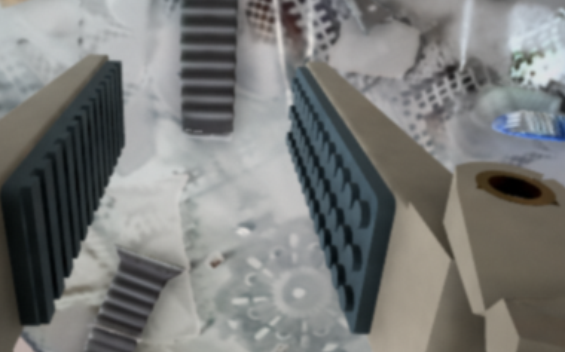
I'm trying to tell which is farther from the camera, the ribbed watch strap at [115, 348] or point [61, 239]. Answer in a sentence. Of the ribbed watch strap at [115, 348] and point [61, 239], the more distant from the viewpoint is the ribbed watch strap at [115, 348].
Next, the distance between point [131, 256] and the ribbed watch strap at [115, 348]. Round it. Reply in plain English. Straight-line distance, point [131, 256] to the ribbed watch strap at [115, 348]: 2 in.
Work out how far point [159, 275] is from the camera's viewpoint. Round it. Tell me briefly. Point [159, 275] appears at a camera distance of 9 in.
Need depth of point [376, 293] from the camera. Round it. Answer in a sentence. Relative to the camera, point [376, 293] sits at a depth of 2 in.
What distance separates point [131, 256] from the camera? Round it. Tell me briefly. The camera sees point [131, 256] at a depth of 9 in.
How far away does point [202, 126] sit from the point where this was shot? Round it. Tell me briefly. The depth of point [202, 126] is 8 in.
